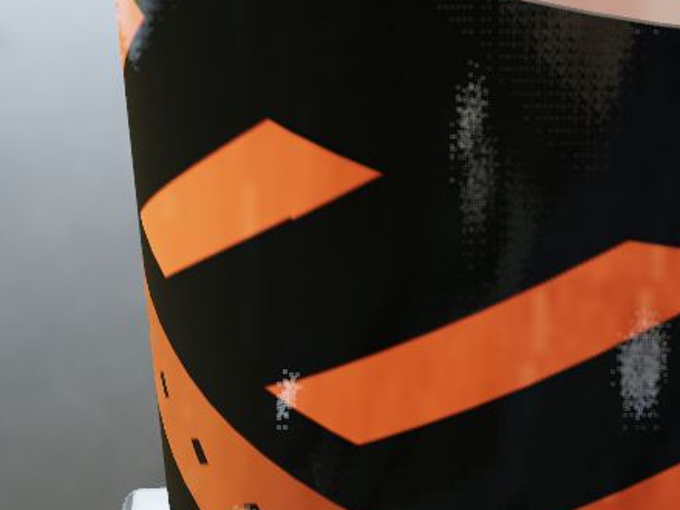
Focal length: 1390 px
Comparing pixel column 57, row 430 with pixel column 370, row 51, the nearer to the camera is pixel column 370, row 51.
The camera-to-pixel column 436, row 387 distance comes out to 7.4 centimetres.
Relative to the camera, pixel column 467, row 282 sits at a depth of 6.8 centimetres.
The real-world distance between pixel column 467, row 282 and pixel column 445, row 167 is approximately 0.7 centimetres.
